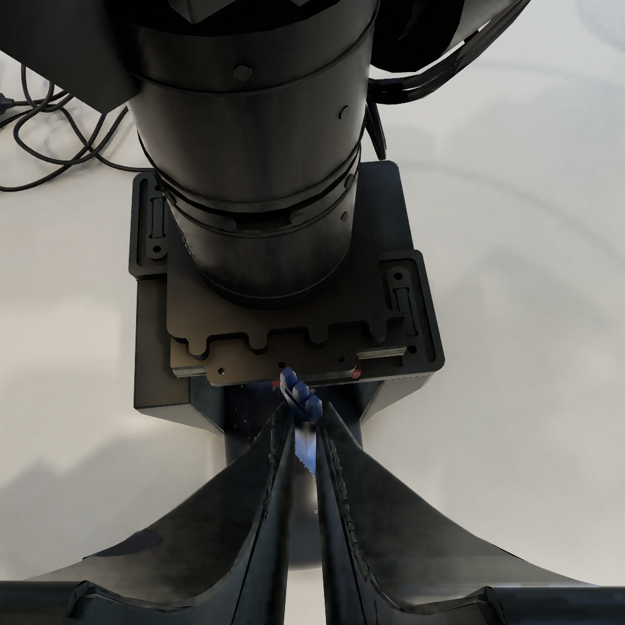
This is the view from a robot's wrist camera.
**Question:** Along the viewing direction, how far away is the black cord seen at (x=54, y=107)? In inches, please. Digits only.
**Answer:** 13.0

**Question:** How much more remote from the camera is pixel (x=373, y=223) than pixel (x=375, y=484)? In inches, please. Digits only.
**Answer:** 5.6

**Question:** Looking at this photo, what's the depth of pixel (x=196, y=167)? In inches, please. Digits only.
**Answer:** 4.4

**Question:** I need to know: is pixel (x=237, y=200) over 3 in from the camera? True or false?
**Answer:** True.

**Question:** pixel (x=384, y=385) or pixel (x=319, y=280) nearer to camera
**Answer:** pixel (x=319, y=280)

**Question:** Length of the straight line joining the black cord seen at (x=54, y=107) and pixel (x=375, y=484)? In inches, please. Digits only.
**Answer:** 13.6

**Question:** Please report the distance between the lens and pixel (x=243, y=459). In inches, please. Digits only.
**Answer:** 3.4

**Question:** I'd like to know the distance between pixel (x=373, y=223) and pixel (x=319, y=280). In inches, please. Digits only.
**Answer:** 2.4

